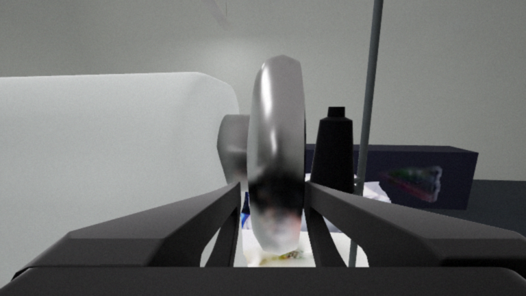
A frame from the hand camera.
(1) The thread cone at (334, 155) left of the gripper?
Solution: no
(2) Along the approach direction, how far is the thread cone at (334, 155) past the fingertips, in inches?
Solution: 7.1
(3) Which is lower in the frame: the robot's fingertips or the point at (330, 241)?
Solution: the point at (330, 241)
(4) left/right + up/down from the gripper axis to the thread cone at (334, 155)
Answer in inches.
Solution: 3.9 right, then 1.8 down
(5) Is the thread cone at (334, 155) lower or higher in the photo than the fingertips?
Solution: higher
